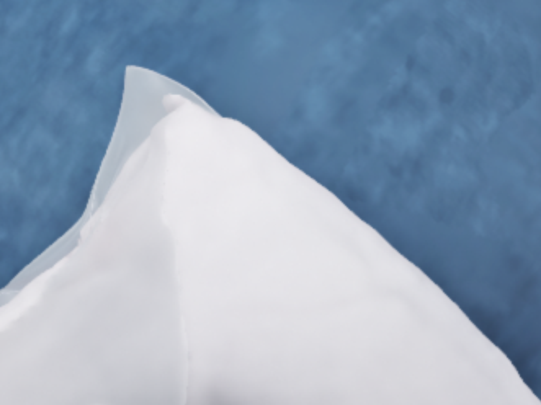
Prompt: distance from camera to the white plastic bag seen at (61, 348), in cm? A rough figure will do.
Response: 13 centimeters

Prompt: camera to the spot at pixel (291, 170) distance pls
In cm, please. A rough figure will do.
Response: 16 centimeters

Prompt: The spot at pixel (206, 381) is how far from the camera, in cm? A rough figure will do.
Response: 13 centimeters

